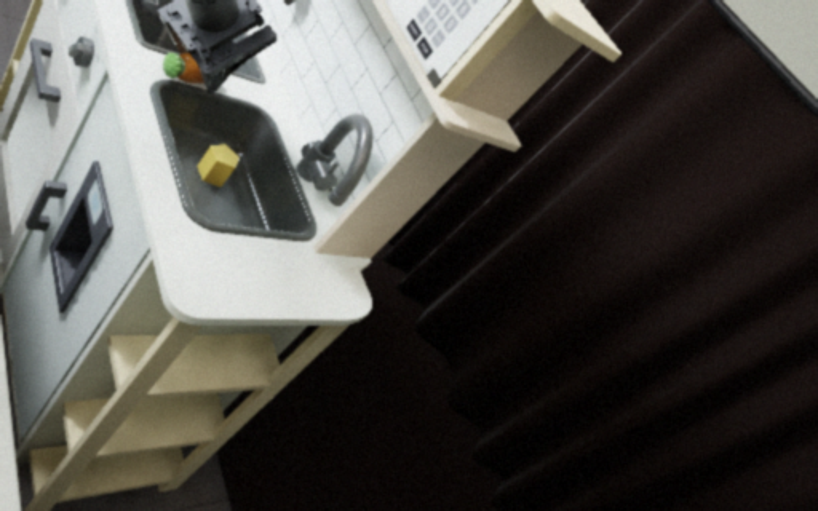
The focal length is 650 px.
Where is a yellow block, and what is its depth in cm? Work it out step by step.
Position in the image: (213, 160)
Opposite edges: (204, 181), (229, 148)
Apparent span = sqrt((229 - 204)**2 + (181 - 148)**2) = 41 px
Physical span ~ 5.4 cm
Depth = focal length * physical span / apparent span = 650 * 5.4 / 41 = 85.6 cm
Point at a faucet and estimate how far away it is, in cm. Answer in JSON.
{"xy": [363, 144], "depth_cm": 75.8}
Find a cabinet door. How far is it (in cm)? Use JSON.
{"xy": [101, 209], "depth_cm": 76.5}
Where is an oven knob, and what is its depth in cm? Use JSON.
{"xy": [82, 56], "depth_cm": 83.9}
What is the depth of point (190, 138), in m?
0.87
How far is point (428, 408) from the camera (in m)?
1.59
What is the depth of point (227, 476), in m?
1.15
